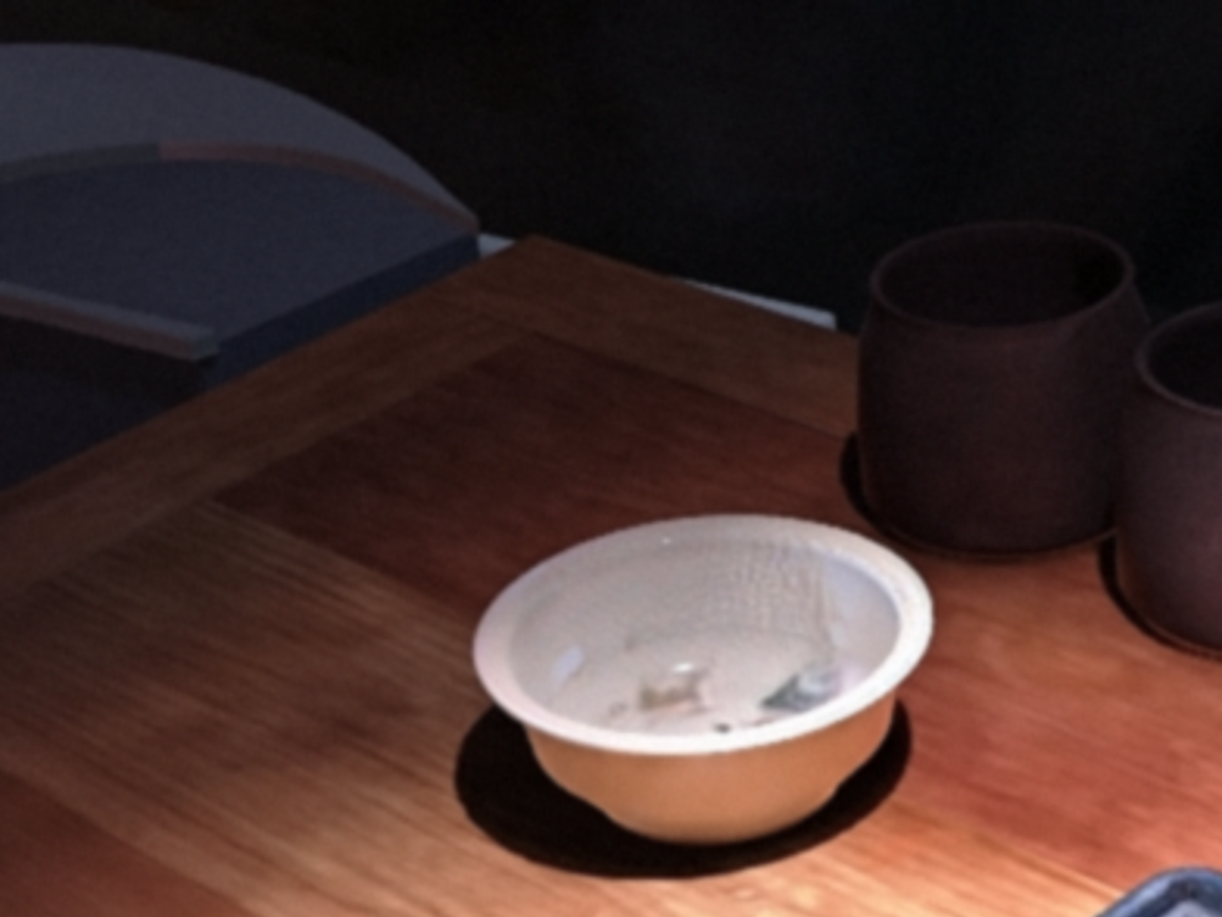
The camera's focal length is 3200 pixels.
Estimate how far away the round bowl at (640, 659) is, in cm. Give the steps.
Real size ~ 15.4 cm
Opposite edges: (480, 679), (900, 679)
Size in pixels = 900 - 480 = 420 px
Distance = focal length * real size / size in pixels = 3200 * 15.4 / 420 = 117.3 cm
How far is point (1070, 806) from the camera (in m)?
1.18
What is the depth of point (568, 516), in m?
1.41
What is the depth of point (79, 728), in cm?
128.5
